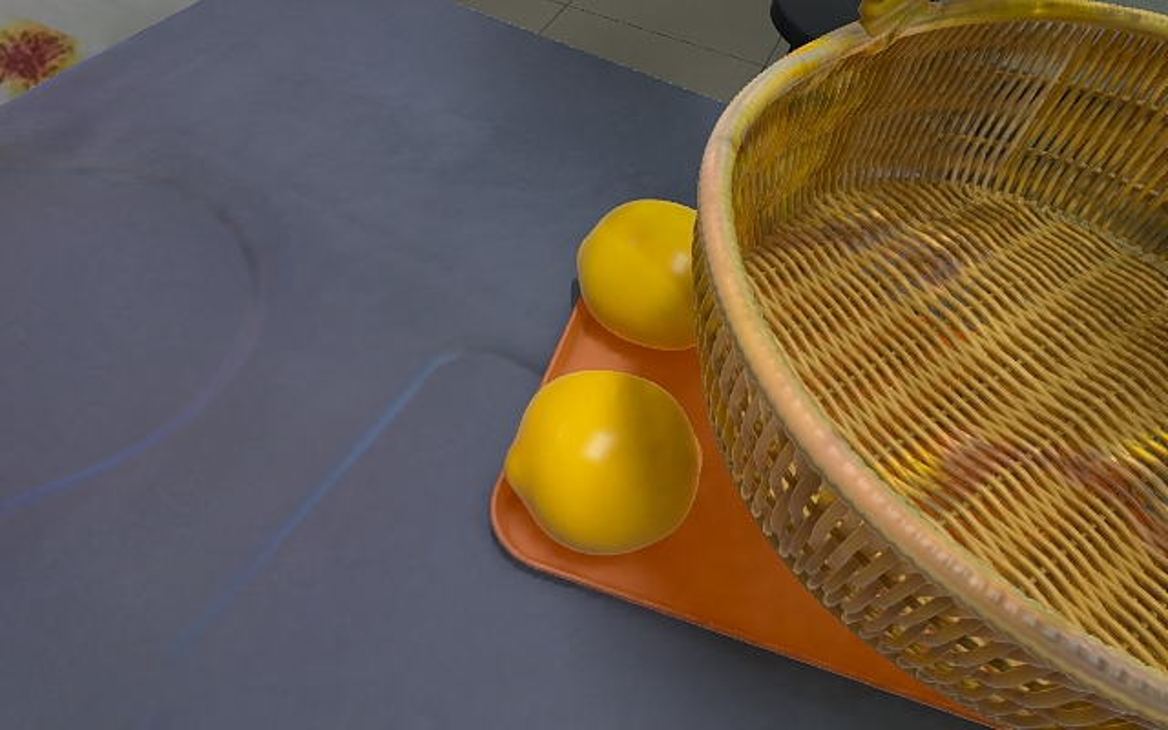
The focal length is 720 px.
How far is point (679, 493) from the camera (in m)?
0.284
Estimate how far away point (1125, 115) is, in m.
0.276
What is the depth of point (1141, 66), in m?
0.264
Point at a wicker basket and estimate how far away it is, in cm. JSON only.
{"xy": [849, 84], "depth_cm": 24.6}
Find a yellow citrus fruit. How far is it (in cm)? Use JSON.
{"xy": [636, 457], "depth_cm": 27.3}
